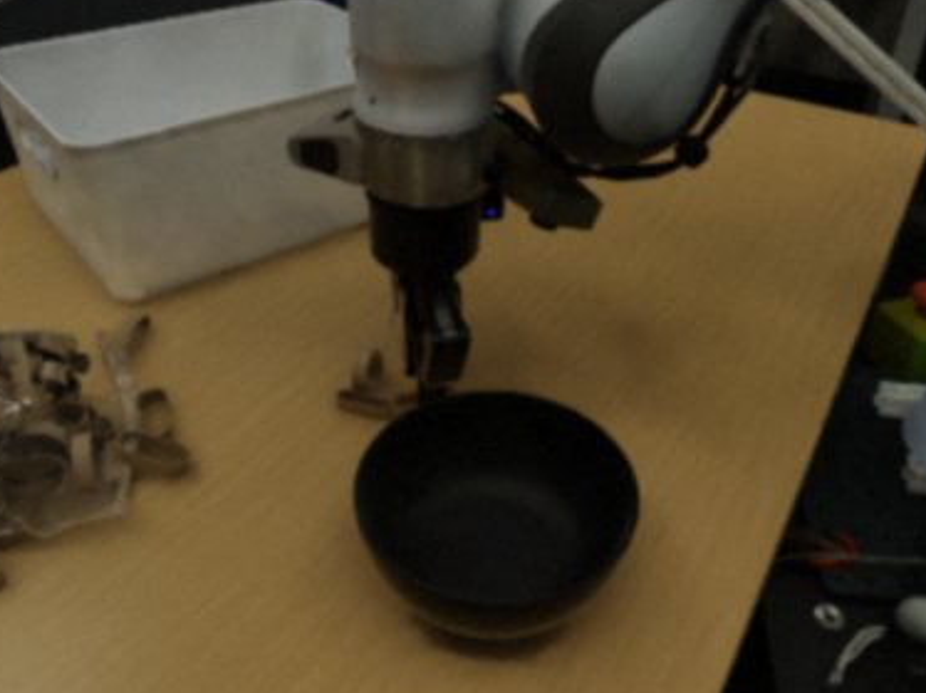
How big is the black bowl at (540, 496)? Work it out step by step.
Actual size ≈ 16.8 cm
Edge pixels: (357, 514), (638, 514)
Apparent size = 638 - 357 = 281 px
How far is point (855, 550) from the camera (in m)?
0.70
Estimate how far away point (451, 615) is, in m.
0.45
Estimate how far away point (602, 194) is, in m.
0.97
